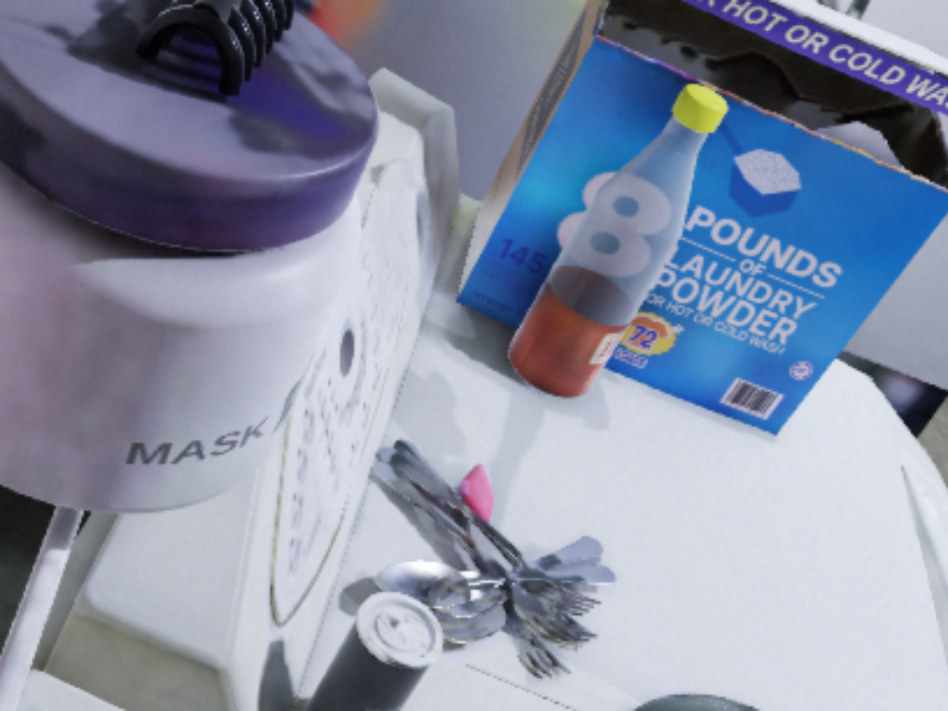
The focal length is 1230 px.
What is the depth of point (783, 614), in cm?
82.7
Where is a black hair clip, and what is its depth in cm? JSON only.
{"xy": [250, 3], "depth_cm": 25.1}
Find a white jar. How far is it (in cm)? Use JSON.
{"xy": [52, 409], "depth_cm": 25.0}
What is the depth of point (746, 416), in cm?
98.7
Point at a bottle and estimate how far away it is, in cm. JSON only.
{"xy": [634, 255], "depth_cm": 84.4}
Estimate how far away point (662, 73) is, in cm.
84.5
